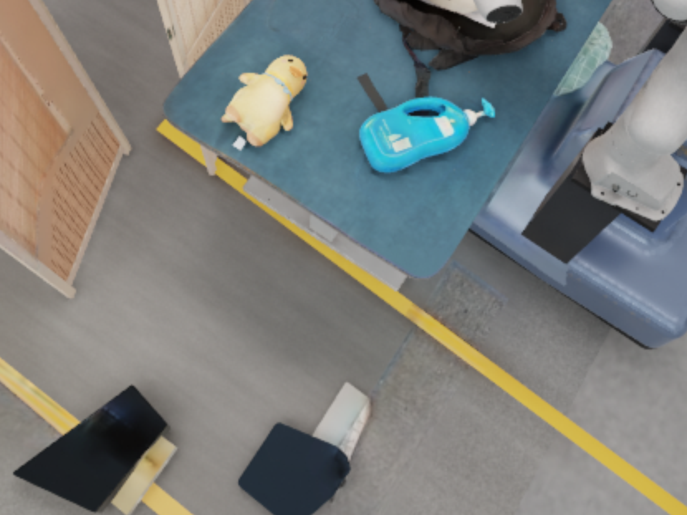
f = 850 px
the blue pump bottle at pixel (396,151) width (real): 0.4 ft
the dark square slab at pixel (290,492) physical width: 0.7 ft
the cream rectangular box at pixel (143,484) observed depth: 7.2 ft
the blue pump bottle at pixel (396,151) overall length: 0.8 ft
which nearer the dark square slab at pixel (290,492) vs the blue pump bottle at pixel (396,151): the blue pump bottle
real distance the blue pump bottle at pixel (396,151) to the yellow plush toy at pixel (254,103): 1.0 ft
